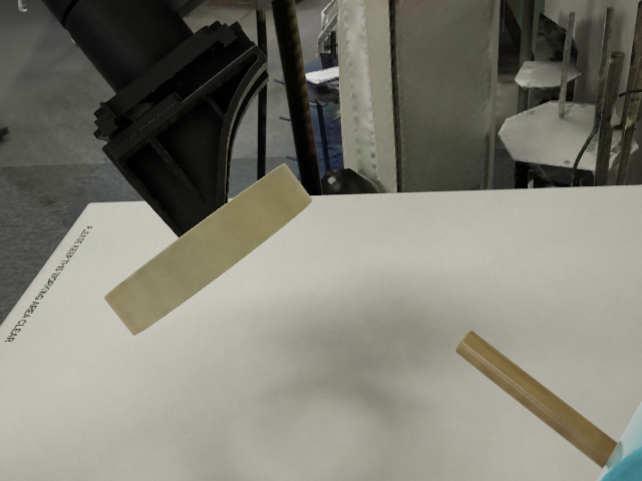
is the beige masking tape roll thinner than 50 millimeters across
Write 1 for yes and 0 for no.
1
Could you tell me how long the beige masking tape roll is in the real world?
~108 millimeters
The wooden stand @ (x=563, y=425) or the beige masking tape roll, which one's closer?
the wooden stand
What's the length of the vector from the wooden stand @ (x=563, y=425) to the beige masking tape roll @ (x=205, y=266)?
~166 millimeters
